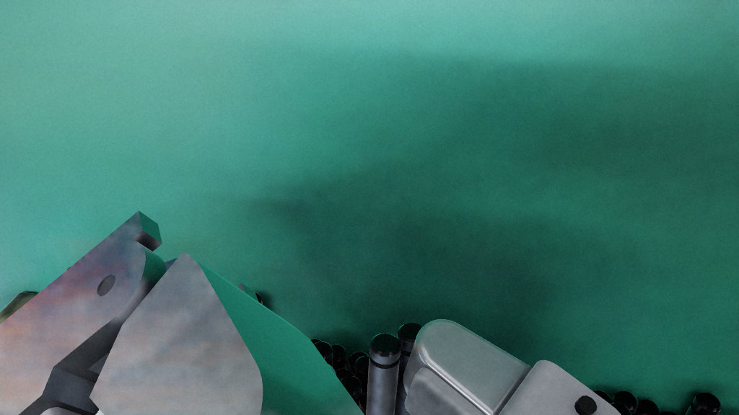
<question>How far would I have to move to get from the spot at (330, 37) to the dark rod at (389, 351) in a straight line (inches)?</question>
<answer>3.2</answer>
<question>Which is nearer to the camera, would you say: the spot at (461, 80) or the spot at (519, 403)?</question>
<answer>spot at (519, 403)</answer>
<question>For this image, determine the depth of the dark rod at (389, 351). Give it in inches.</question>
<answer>5.5</answer>
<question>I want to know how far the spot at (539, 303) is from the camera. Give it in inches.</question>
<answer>7.1</answer>
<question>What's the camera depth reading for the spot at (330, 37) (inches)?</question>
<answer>5.7</answer>
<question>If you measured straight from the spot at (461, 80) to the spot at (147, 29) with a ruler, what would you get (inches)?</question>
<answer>3.3</answer>
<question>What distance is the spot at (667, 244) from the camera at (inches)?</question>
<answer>6.4</answer>
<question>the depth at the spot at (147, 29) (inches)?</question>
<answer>5.9</answer>
